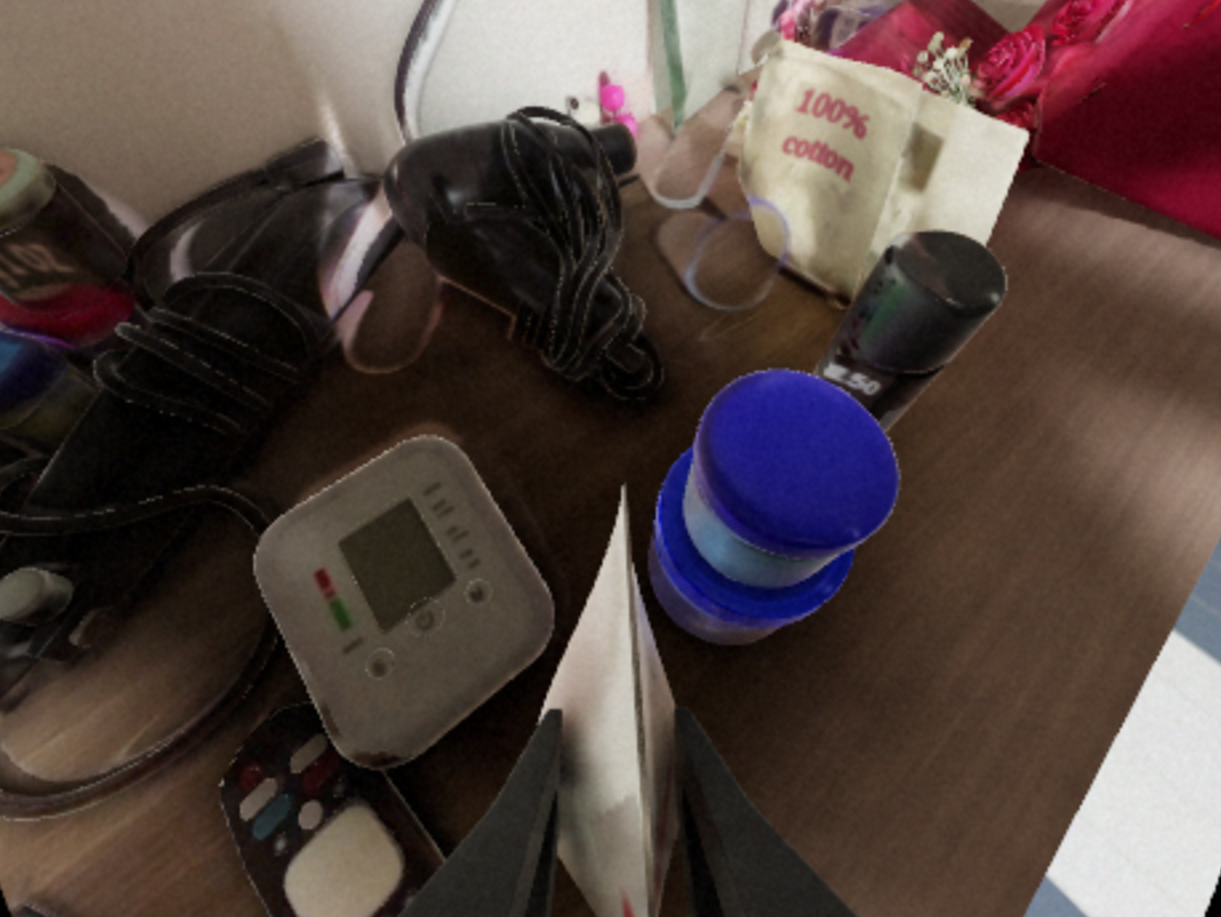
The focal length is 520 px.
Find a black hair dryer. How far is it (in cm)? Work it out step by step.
Position in the image: (470, 206)
Endpoints: (461, 287), (538, 122)
Apparent size = √((538 - 461)² + (287 - 122)²) = 182 px
True size ≈ 11.4 cm
Distance = focal length · true size / apparent size = 520 · 11.4 / 182 = 32.6 cm
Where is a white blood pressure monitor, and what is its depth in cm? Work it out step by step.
Position in the image: (406, 585)
Endpoints: (329, 485), (468, 711)
Apparent size = √((468 - 329)² + (711 - 485)²) = 265 px
True size ≈ 11.0 cm
Distance = focal length · true size / apparent size = 520 · 11.0 / 265 = 21.6 cm
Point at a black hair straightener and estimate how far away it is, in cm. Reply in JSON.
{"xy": [259, 318], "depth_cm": 28.8}
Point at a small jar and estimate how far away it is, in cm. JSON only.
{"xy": [33, 427], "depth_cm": 23.5}
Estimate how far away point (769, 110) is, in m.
0.33
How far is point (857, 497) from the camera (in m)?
0.14
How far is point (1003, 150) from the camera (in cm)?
27.0
